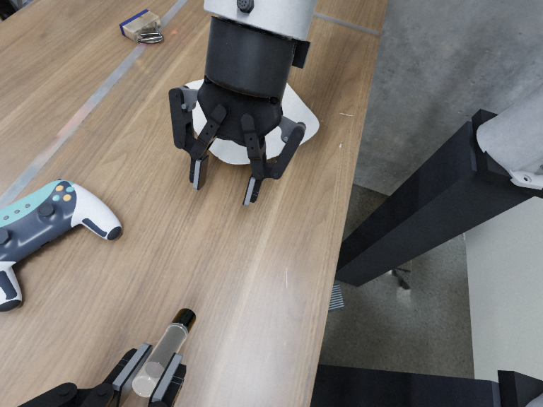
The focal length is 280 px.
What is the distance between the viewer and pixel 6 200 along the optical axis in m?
0.390

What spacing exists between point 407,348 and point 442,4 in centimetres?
125.8

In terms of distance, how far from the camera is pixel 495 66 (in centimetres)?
90.0

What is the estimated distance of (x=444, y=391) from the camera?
442 millimetres

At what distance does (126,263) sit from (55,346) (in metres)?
0.111

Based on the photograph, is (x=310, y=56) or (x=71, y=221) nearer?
(x=71, y=221)

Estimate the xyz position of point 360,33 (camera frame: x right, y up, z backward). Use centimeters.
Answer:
(22.4, 43.0, -71.5)

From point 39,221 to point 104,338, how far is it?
159 millimetres

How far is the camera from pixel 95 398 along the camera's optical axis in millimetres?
160

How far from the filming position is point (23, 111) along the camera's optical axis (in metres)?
0.462

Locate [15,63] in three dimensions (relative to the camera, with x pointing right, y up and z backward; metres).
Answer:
(-0.460, 0.252, -0.508)

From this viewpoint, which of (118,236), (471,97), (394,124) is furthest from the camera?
(394,124)

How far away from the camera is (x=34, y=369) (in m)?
0.308

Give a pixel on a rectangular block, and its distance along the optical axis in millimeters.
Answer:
(145, 25), 576 millimeters

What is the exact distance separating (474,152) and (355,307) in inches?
35.01

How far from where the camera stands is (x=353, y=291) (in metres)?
1.290

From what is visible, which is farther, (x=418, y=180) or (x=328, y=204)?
(x=418, y=180)

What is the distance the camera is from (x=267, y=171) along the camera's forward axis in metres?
0.297
